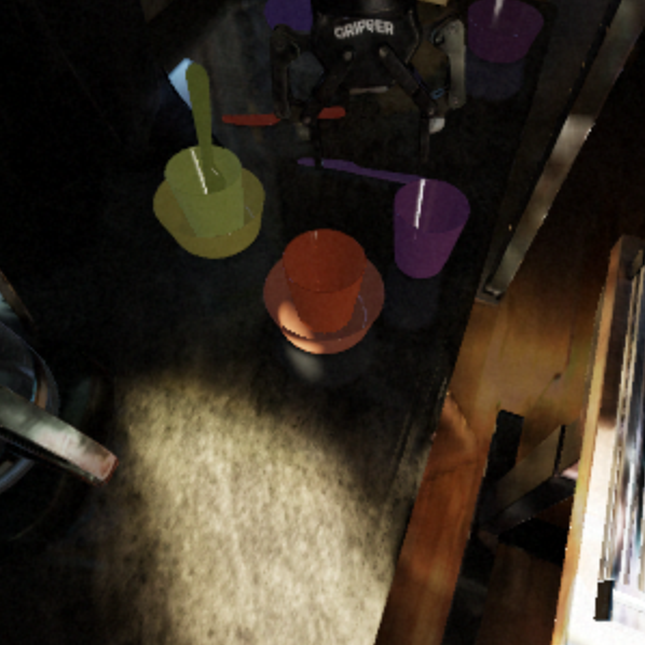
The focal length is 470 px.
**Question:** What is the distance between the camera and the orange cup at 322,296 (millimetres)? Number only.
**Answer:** 419

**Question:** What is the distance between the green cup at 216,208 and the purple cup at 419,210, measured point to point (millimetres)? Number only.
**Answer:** 217

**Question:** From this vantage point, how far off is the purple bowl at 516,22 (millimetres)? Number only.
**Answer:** 810

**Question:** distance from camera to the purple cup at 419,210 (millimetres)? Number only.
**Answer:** 528

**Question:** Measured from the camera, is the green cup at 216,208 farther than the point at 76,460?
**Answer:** yes

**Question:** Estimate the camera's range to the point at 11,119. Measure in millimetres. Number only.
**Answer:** 556

